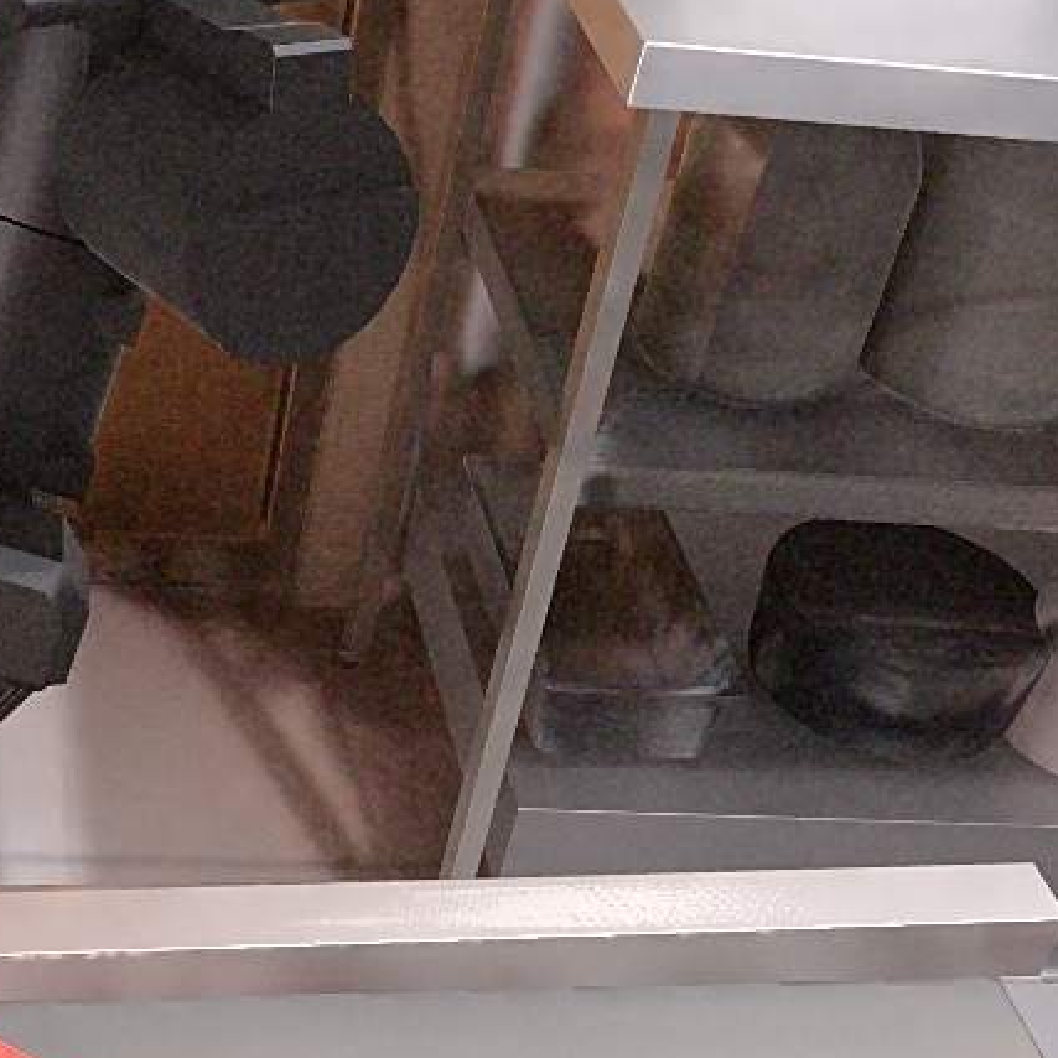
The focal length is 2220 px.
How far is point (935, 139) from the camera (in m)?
1.579
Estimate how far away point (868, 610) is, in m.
1.811
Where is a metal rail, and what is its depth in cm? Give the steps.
Location: (174, 940)
Opposite edges: (457, 879), (460, 990)
Size in pixels = sqrt((460 - 457)^2 + (990 - 879)^2) = 111 px
Physical size ≈ 3.6 cm
Depth = focal length * physical size / size in pixels = 2220 * 3.6 / 111 = 72.0 cm
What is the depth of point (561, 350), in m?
1.641
